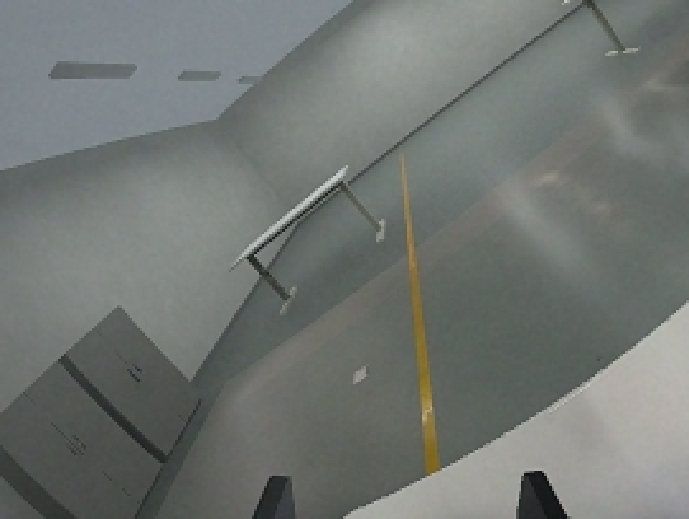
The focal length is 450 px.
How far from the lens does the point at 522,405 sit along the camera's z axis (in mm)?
1383

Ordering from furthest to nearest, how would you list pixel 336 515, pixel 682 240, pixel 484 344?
pixel 484 344 → pixel 336 515 → pixel 682 240

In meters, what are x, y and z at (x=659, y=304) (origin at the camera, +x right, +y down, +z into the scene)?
(1.002, 0.177, 1.214)

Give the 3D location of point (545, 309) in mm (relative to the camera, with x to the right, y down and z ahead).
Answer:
(796, 216, 1695)

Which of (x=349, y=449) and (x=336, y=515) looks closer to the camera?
(x=336, y=515)

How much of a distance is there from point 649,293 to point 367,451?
125.6cm

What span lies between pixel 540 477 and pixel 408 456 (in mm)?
1639

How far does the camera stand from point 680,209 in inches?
56.37

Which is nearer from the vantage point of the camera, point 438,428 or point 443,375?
point 438,428

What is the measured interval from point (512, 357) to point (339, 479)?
868mm

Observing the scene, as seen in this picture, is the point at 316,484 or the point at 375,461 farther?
the point at 316,484

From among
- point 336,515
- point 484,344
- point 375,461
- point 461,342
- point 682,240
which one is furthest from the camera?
point 461,342

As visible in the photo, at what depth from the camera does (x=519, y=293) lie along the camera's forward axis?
192.3 cm

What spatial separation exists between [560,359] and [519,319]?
15.01 inches

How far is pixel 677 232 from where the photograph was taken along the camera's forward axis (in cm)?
136.3

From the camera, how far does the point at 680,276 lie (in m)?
1.216

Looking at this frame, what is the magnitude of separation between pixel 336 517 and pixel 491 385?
780mm

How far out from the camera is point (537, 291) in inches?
72.09

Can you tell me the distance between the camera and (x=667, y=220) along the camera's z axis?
1459 mm

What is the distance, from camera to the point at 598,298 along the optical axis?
148.3 cm

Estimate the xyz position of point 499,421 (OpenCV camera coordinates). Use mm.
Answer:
(503, 556, 1407)

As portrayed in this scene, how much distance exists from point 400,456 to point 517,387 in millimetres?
517

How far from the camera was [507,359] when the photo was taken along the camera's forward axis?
5.366 feet
